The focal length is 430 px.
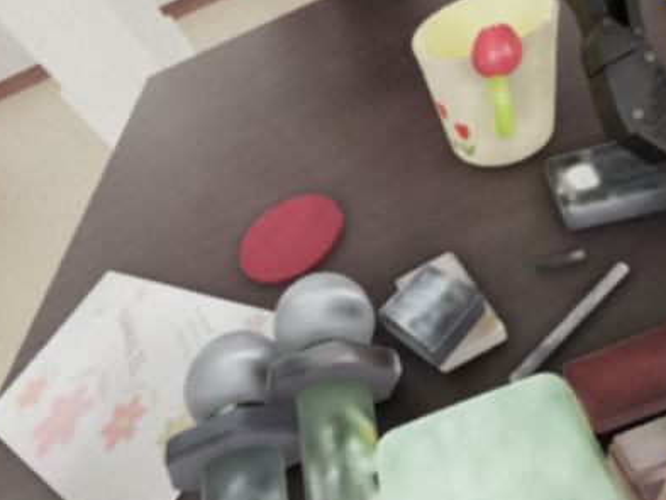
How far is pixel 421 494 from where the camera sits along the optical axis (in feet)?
0.550

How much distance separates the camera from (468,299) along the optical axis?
219mm

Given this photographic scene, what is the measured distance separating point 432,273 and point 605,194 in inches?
4.44

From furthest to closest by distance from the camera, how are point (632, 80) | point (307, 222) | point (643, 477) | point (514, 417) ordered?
point (307, 222) → point (632, 80) → point (514, 417) → point (643, 477)

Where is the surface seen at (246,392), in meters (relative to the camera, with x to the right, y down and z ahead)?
(-0.040, 0.068, 0.222)

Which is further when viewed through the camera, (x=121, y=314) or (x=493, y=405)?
(x=121, y=314)

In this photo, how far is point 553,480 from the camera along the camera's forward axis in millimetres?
150

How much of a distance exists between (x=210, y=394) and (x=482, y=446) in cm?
12.8

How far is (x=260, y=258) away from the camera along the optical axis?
353mm

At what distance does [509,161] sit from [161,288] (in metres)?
0.291

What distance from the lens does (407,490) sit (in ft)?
0.559

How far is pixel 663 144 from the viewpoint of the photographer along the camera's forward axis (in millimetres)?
188

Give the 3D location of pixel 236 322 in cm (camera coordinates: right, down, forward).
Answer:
(-6.5, 5.0, 31.8)

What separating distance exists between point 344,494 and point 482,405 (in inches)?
2.55

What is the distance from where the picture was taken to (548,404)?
16.6 cm

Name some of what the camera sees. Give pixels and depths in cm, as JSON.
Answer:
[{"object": "red round coaster", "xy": [317, 217], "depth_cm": 35.6}, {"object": "pale yellow cup", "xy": [497, 97], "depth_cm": 22.8}, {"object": "gray ball-ended rod", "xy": [238, 439], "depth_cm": 20.0}]

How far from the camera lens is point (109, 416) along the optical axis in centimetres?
31.1

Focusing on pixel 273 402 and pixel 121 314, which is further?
pixel 121 314
